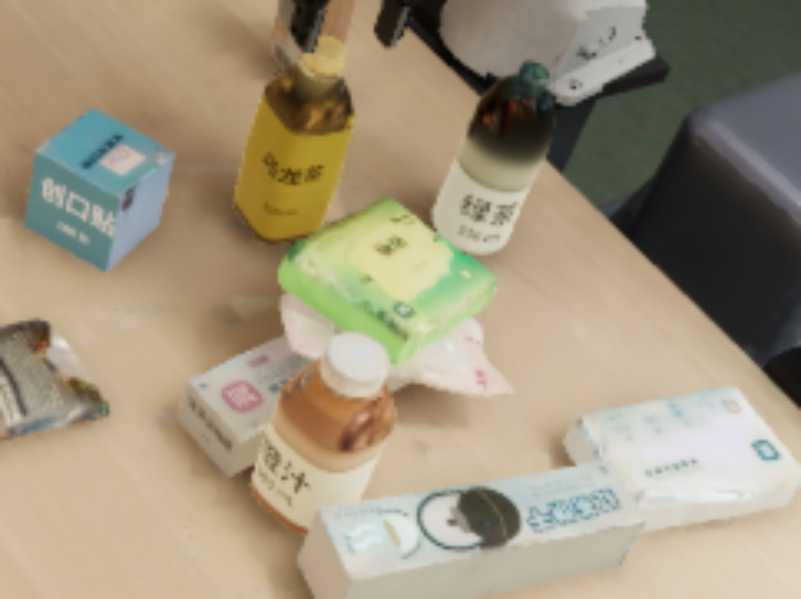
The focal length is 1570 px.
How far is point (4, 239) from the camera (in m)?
1.141
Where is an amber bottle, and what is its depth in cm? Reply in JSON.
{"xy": [306, 445], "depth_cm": 97.5}
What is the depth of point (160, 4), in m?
1.387
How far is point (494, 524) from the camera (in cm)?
101.3
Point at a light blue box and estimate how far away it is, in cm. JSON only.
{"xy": [87, 180], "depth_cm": 109.8}
